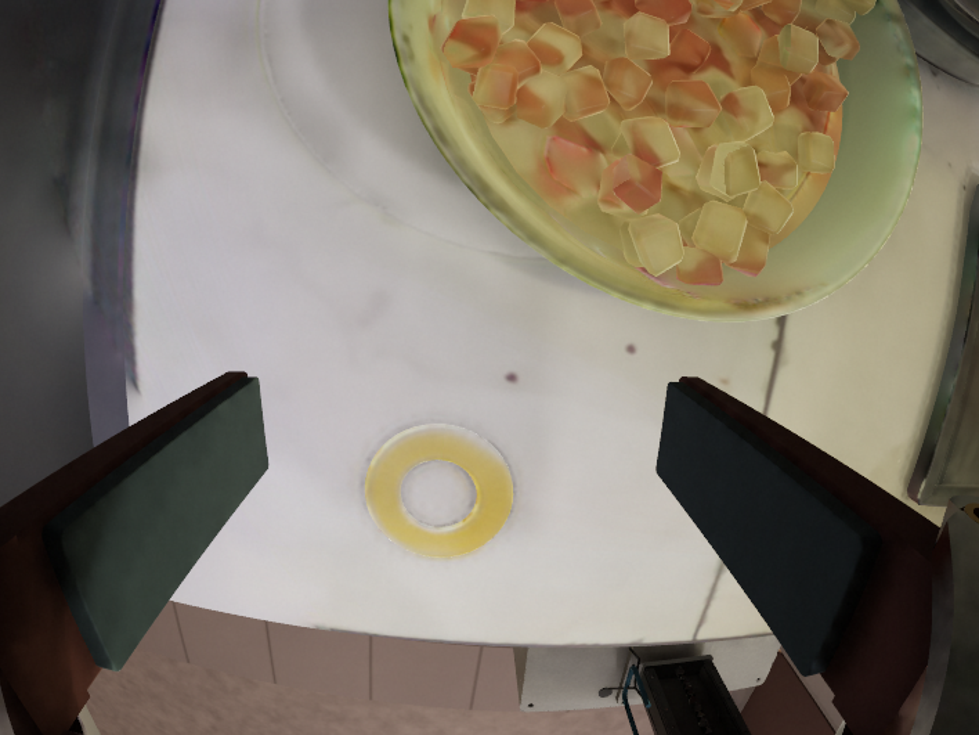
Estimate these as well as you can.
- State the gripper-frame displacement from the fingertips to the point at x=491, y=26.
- 10 millimetres to the right, then 111 millimetres up, then 70 millimetres forward
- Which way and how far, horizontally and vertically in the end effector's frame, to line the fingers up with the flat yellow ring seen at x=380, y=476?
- 39 millimetres to the left, then 71 millimetres down
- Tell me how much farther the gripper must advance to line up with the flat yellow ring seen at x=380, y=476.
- 111 millimetres
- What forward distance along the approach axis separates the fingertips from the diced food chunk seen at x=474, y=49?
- 68 millimetres
